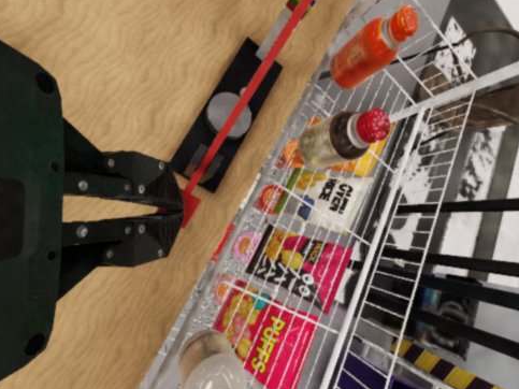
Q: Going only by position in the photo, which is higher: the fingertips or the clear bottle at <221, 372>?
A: the fingertips
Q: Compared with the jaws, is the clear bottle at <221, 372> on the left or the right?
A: right
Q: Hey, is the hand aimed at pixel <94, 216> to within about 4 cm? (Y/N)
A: N
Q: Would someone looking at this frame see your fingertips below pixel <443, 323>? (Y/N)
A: N
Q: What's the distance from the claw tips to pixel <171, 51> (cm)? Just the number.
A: 17.0
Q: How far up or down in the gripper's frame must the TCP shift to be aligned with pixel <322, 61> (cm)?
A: up 25.7
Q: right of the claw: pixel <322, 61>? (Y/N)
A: Y
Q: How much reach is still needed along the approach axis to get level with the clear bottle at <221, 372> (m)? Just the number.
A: 0.045
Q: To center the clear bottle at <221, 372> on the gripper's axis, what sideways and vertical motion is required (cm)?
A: right 2.5, then down 15.6
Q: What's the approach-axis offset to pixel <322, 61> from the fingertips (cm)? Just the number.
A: 22.3
